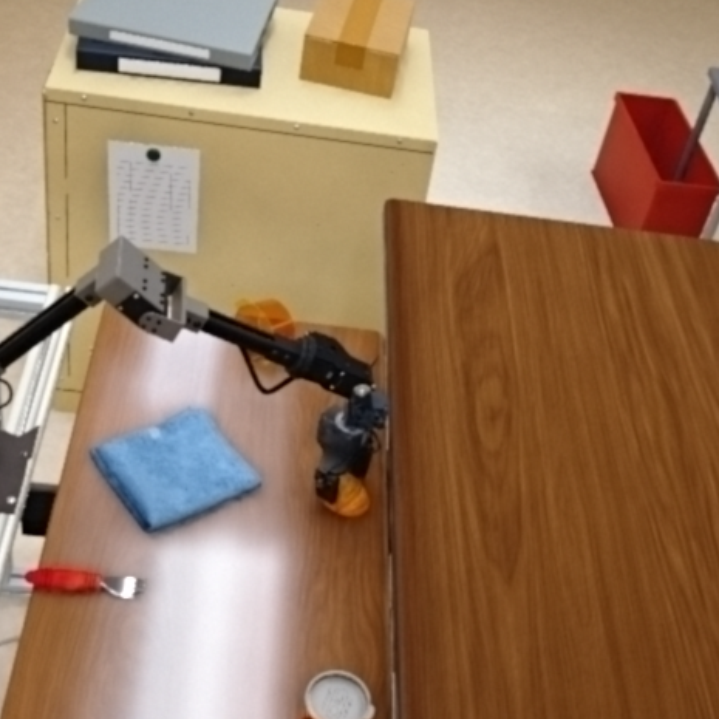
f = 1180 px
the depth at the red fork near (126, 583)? Roughly 1.28 metres.
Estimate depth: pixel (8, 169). Roughly 2.90 metres from the viewpoint.
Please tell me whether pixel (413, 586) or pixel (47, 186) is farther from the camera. That's pixel (47, 186).
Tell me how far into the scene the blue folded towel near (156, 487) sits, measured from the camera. Around 1.37 metres.
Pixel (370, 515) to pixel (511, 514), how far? approx 0.19 metres
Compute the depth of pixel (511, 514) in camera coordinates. 1.30 metres.
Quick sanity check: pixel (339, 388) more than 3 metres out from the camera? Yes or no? No
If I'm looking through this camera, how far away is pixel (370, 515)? 1.41 metres, roughly.
